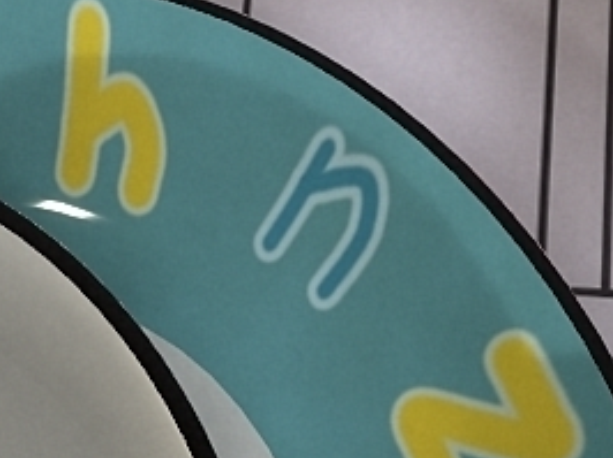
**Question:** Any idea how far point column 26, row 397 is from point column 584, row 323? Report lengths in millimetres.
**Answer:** 69 millimetres

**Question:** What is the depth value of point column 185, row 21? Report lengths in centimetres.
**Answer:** 15.7 centimetres

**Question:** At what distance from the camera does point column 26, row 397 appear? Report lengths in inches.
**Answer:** 5.6 inches

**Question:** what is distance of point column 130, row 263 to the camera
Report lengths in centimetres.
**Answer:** 17.2 centimetres

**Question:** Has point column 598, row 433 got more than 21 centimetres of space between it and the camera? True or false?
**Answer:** false

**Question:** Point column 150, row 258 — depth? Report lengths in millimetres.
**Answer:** 171 millimetres

